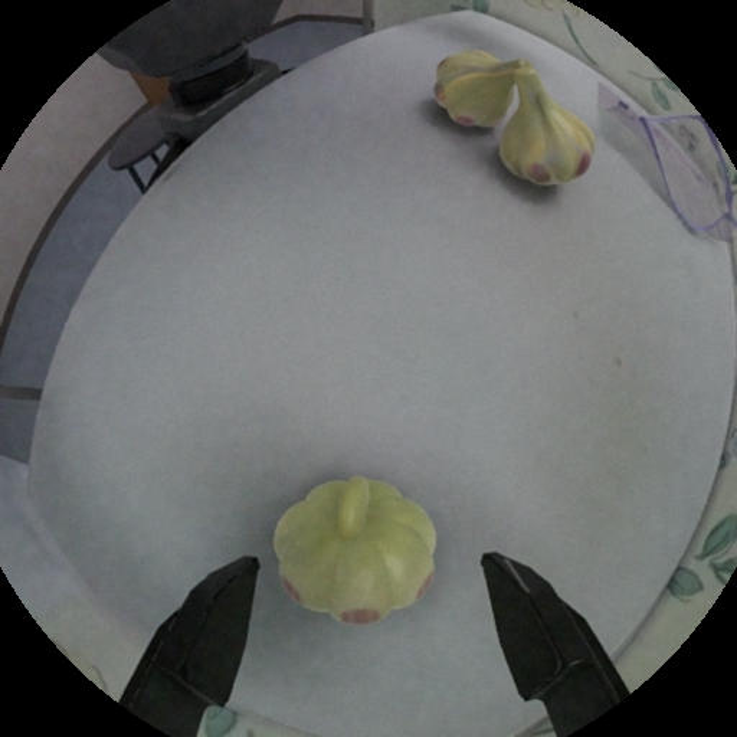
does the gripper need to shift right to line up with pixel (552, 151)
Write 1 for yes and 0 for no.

1

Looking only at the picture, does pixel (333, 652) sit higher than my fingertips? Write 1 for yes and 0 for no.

0.

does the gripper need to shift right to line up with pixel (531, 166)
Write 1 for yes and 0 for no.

1

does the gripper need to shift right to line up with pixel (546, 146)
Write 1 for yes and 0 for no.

1

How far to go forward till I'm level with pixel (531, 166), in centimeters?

That'd be 6.7 cm.

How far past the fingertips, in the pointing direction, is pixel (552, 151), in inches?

2.1 in in the pointing direction.

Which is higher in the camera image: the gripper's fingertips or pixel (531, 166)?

In the camera image, pixel (531, 166) appears higher than the gripper's fingertips.

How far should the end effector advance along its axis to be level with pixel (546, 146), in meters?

0.054 m along the approach axis.

